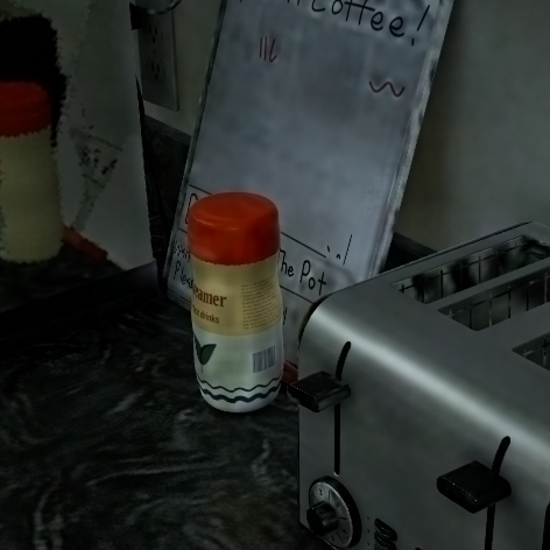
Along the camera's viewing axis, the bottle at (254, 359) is 40 inches out.
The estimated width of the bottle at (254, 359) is 3 inches.
